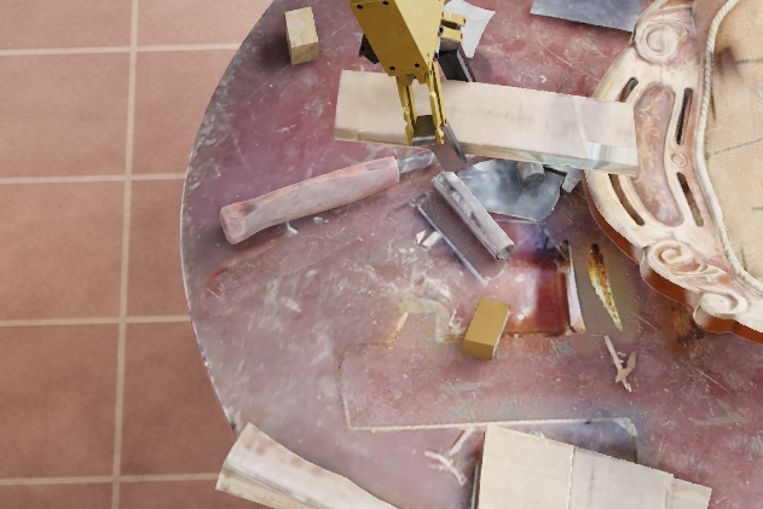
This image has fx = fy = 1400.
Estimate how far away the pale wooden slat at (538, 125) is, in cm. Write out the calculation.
Physical span ≈ 7.2 cm
Endpoints: (533, 163), (543, 90)
Span in the image = √((543 - 533)² + (163 - 90)²) = 74 px
Depth = focal length × physical span / span in the image = 1400 × 7.2 / 74 = 136.2 cm
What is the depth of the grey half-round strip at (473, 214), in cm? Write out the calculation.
Physical span ≈ 11.3 cm
Endpoints: (439, 173), (508, 256)
Span in the image = √((508 - 439)² + (256 - 173)²) = 108 px
Depth = focal length × physical span / span in the image = 1400 × 11.3 / 108 = 146.5 cm
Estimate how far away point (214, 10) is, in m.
2.600
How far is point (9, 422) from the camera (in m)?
2.229
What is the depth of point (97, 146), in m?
2.466
